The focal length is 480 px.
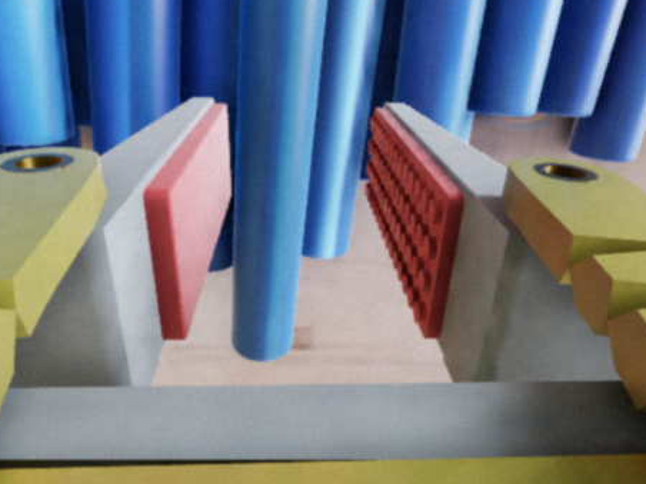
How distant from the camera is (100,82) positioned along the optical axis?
0.12 meters

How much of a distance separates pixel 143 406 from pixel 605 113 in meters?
0.19

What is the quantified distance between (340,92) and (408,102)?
0.02 metres

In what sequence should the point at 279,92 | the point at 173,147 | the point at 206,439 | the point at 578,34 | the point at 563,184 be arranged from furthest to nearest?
the point at 578,34 > the point at 279,92 > the point at 173,147 > the point at 563,184 > the point at 206,439

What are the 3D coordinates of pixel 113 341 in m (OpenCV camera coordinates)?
(-0.021, 0.010, 0.048)

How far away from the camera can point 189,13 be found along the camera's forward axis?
129 mm

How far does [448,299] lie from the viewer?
0.207 feet

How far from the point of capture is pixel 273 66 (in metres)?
0.12

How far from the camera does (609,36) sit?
6.28 inches

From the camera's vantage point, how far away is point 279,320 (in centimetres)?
16.4

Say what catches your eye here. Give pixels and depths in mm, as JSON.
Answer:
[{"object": "blue candle", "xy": [280, 73], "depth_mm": 126}]

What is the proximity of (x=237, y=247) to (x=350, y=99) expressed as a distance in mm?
58

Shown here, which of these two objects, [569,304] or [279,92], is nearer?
[569,304]

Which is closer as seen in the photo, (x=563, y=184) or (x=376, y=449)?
(x=376, y=449)

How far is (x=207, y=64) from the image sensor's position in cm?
13.3

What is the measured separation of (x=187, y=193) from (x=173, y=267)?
0.037 ft

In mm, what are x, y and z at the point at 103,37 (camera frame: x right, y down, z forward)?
(-53, -50, 117)

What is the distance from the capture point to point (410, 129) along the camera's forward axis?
85 millimetres
